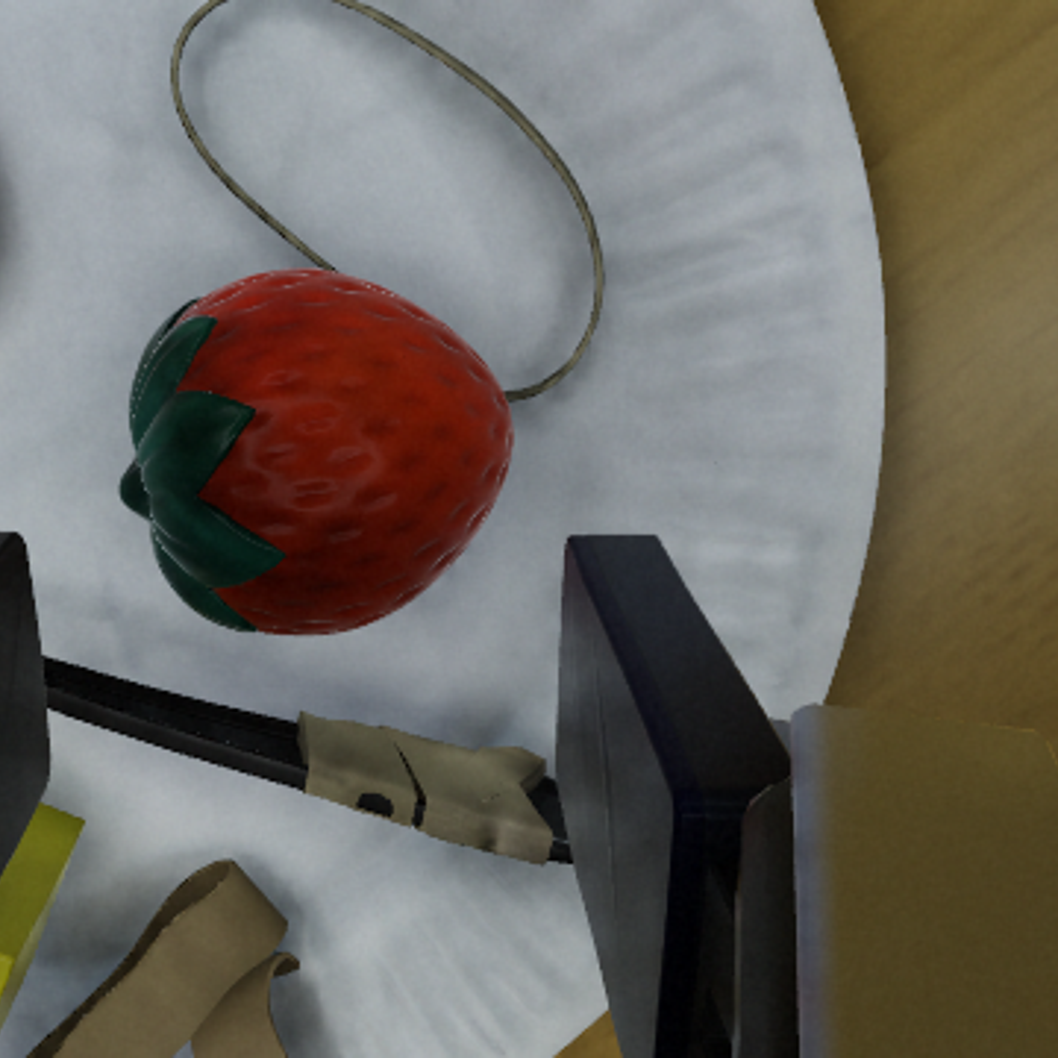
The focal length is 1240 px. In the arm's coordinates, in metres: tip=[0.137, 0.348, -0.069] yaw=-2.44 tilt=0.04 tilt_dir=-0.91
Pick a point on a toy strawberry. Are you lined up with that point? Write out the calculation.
Toy strawberry: pixel (307, 459)
Spot straight below the gripper: (323, 535)
Error right in the image ≈ -0.002 m
Error up in the image ≈ 0.008 m
Image right, in the arm's axes = (cos(yaw), sin(yaw)) = (cos(-2.44), sin(-2.44)) = (-0.764, -0.645)
Image up, in the arm's axes = (-sin(yaw), cos(yaw)) = (0.645, -0.764)
Move = error right * image right + error up * image up = -0.002 * (-0.764, -0.645) + 0.008 * (0.645, -0.764) = (0.007, -0.005) m
New position = tip + move = (0.137, 0.348) + (0.007, -0.005) = (0.144, 0.343) m
Length of the move = sqrt(0.007^2 + (-0.005)^2) = 0.009 m
Lined up (within 0.02 m)? 0.009 < 0.02, so yes
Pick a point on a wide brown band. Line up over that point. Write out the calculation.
Wide brown band: pixel (166, 962)
Spot straight below the gripper: (323, 535)
Error right in the image ≈ -0.025 m
Error up in the image ≈ -0.069 m
Image right, in the arm's axes = (cos(yaw), sin(yaw)) = (cos(-2.44), sin(-2.44)) = (-0.764, -0.645)
Image up, in the arm's axes = (-sin(yaw), cos(yaw)) = (0.645, -0.764)
Move = error right * image right + error up * image up = -0.025 * (-0.764, -0.645) + (-0.069) * (0.645, -0.764) = (-0.025, 0.069) m
New position = tip + move = (0.137, 0.348) + (-0.025, 0.069) = (0.112, 0.417) m
Length of the move = sqrt((-0.025)^2 + 0.069^2) = 0.073 m
Lined up to begin with (within 0.02 m)? 0.073 >= 0.02, so no
